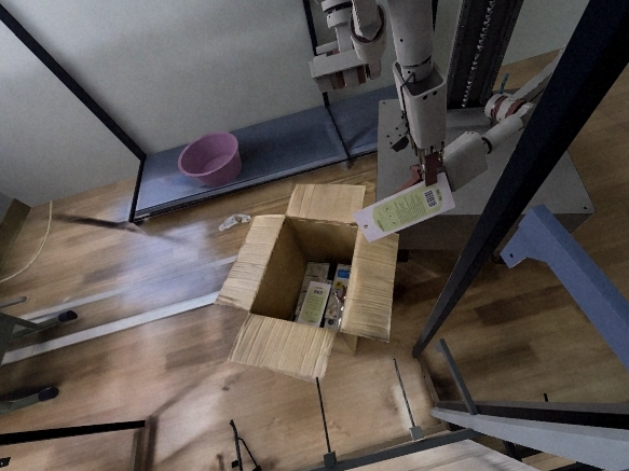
Operator: Judging by depth only, is the low dark shelf at 315,130 nearer to the viewer than the flat rectangular package at 406,208?
Robot: No.
Operator: From where the camera is, is the brown cardboard box at 258,288 the more distant one compared to the pink basin at 208,155?
Robot: No.
Operator: Which is closer to where the photo was taken from, the surface at 479,33 or the surface at 255,142?
Robot: surface at 479,33
Operator: For the surface at 187,360 and the surface at 158,86, which is farther from the camera?
Robot: surface at 158,86
